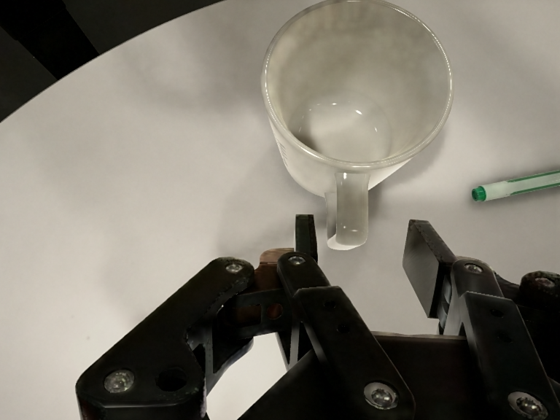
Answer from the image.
<question>From the camera, how far is the point at <532, 118>?
[A] 63mm [B] 176mm [C] 294mm [D] 105mm</question>
<answer>C</answer>
<question>Give the depth of the point at <389, 60> relative to the camera.
[A] 115mm [B] 238mm [C] 56mm</question>
<answer>B</answer>
<question>The white cup at <326, 115> is how far from the camera?
[A] 172mm [B] 104mm [C] 286mm [D] 476mm</question>
<answer>C</answer>
<question>Does the point at <344, 84> sit beyond the 100mm mark from the camera?
[A] Yes [B] No</question>
<answer>A</answer>
<question>Between the point at <532, 118> and the point at <201, 72>, how far is it?
[A] 46mm [B] 137mm [C] 238mm [D] 79mm</question>
<answer>C</answer>
